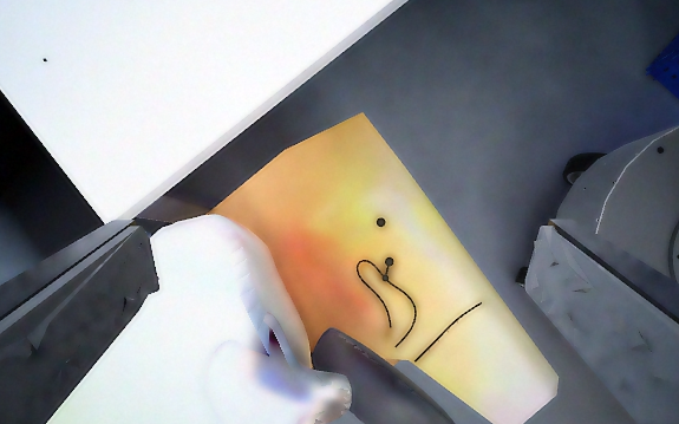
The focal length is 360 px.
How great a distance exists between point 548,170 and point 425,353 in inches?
31.84

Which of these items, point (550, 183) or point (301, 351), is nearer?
point (301, 351)

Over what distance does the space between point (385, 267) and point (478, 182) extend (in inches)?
26.97

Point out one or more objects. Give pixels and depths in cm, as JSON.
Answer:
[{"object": "white plastic bag", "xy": [239, 408], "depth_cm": 21.7}]

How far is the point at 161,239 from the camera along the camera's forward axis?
0.895 feet

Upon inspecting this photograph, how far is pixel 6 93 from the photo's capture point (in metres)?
0.298

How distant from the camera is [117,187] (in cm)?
28.9

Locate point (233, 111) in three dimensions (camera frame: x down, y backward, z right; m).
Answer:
(-0.079, -0.293, -0.085)

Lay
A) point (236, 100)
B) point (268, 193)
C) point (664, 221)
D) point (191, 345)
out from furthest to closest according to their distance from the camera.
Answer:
point (664, 221) > point (268, 193) > point (236, 100) > point (191, 345)

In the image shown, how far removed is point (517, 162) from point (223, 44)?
0.907 m

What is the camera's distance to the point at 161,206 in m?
0.322

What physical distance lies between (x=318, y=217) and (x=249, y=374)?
0.216 m

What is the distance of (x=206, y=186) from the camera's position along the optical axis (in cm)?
100.1

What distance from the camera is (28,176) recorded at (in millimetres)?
1013

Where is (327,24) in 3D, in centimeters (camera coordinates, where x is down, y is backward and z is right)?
(-14.9, -29.9, -0.9)

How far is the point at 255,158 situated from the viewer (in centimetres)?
100.6

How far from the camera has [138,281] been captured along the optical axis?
0.067m

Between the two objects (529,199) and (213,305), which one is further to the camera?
(529,199)
